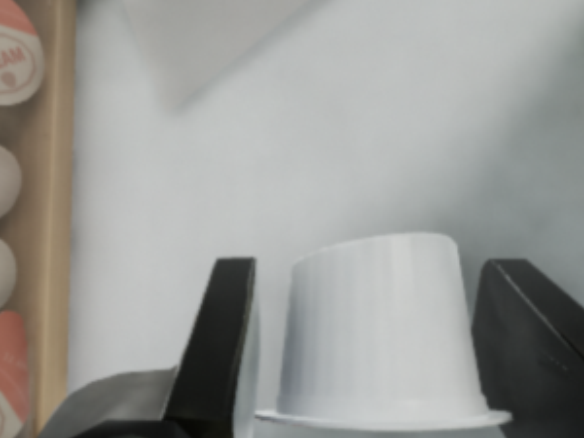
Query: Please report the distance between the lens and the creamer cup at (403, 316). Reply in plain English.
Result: Looking through the camera, the creamer cup at (403, 316) is about 62 millimetres away.
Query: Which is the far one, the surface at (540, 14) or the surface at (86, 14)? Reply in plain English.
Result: Between the surface at (540, 14) and the surface at (86, 14), the object deeper in the scene is the surface at (86, 14).
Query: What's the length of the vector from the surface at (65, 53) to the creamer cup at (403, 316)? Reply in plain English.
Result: Measured in 3D, the distance from the surface at (65, 53) to the creamer cup at (403, 316) is 145 millimetres.
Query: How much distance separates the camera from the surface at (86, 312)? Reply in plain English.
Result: In camera coordinates, the surface at (86, 312) has a depth of 150 millimetres.
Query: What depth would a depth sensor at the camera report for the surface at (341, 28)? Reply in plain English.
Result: The distance from the camera to the surface at (341, 28) is 138 millimetres.
